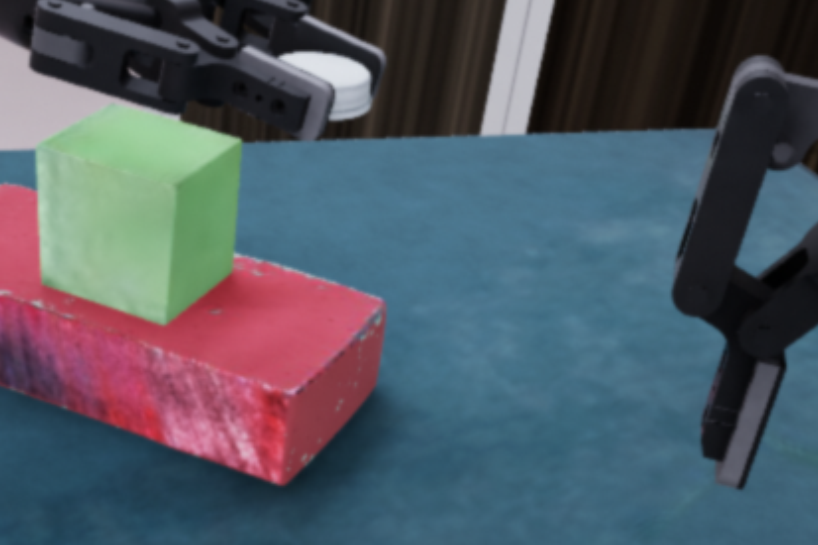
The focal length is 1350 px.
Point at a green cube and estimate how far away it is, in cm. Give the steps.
Location: (113, 228)
Endpoints: (126, 312), (141, 111)
Apparent span = sqrt((141 - 126)^2 + (312 - 111)^2) = 202 px
Real span: about 9.9 cm
Distance from the camera = focal length * real span / apparent span = 1350 * 9.9 / 202 = 66.2 cm
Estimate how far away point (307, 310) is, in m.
0.643
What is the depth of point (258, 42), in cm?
54.4
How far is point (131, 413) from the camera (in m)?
0.624
